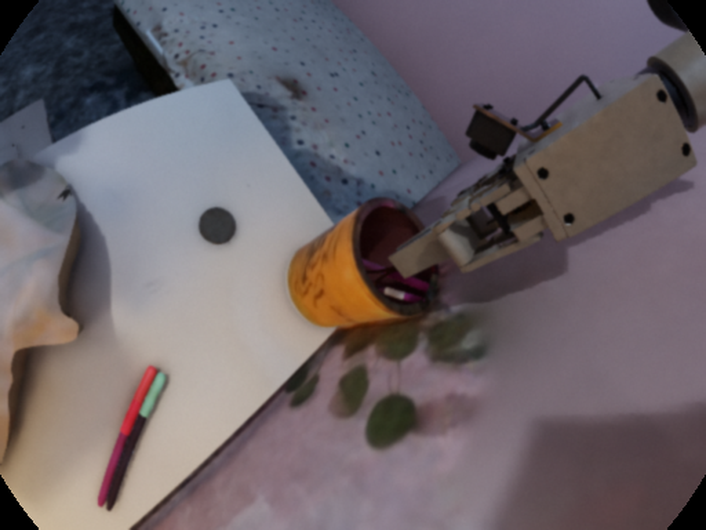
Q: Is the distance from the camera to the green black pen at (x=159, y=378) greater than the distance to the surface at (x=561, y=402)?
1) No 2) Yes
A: 2
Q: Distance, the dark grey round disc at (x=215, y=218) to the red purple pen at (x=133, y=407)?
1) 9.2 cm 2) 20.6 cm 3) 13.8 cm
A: 2
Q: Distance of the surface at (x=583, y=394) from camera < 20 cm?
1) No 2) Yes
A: 2
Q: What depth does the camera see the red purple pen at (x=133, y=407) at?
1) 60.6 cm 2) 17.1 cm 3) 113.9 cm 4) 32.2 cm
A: 2
